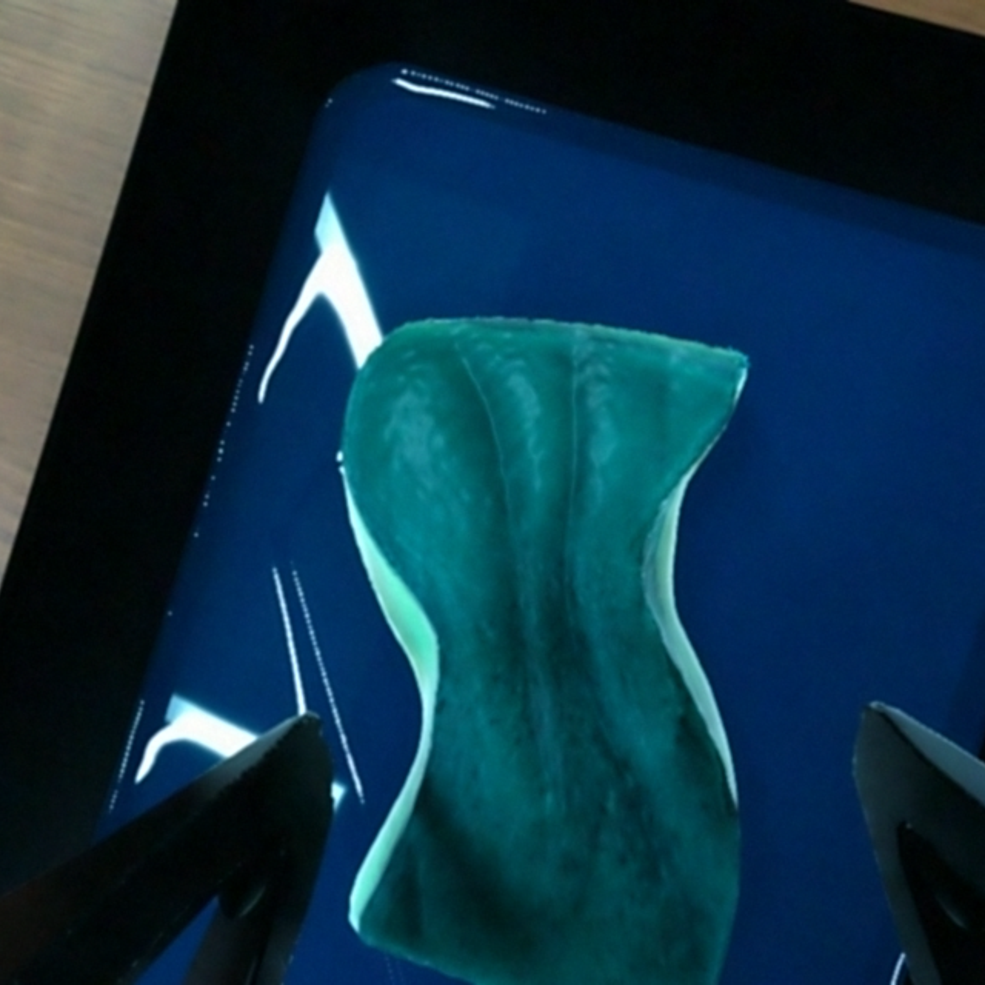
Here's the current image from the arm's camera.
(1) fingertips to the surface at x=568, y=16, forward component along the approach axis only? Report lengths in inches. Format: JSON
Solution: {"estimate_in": 2.4}
